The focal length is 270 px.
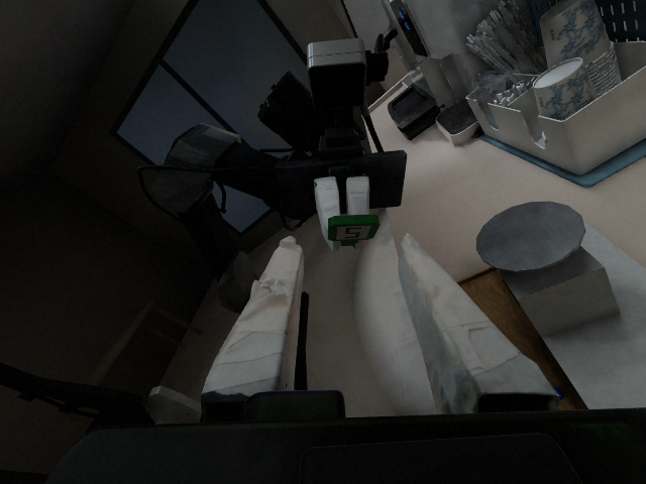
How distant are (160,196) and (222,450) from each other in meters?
0.42

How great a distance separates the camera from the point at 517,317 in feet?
1.09

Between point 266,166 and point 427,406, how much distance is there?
126.7 centimetres

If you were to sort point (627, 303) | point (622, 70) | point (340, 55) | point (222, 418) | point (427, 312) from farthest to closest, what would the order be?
1. point (622, 70)
2. point (627, 303)
3. point (340, 55)
4. point (427, 312)
5. point (222, 418)

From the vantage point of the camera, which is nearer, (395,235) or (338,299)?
(395,235)

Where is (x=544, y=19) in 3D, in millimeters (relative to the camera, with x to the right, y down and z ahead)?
(317, -319, 385)

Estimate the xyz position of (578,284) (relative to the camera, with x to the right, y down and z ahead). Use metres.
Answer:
(0.211, 0.035, 0.222)

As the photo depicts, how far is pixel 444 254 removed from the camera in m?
0.48

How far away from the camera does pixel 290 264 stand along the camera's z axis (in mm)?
108

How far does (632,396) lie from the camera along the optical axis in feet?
0.68

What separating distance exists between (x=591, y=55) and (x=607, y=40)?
0.02 meters

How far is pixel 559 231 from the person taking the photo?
21.3 cm

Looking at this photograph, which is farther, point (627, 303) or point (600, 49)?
point (600, 49)

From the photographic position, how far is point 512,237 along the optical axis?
0.24 meters

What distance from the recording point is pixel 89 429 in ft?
0.95

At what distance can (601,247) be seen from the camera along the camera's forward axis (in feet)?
0.93

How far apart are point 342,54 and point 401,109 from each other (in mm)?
906
